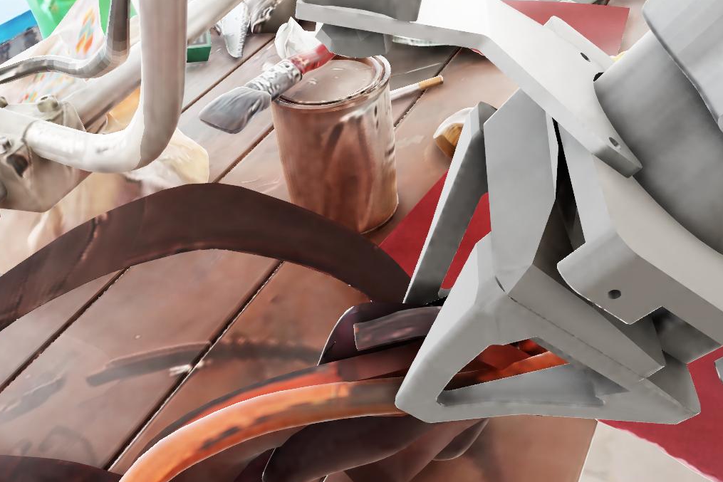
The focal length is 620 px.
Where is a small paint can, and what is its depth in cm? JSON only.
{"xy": [322, 177], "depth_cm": 40.7}
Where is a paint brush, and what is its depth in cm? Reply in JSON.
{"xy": [274, 82], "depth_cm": 38.1}
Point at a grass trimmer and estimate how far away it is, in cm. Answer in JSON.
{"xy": [39, 155], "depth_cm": 35.8}
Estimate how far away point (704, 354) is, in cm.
15.6
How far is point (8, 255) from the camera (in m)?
0.45
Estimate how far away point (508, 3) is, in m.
0.65
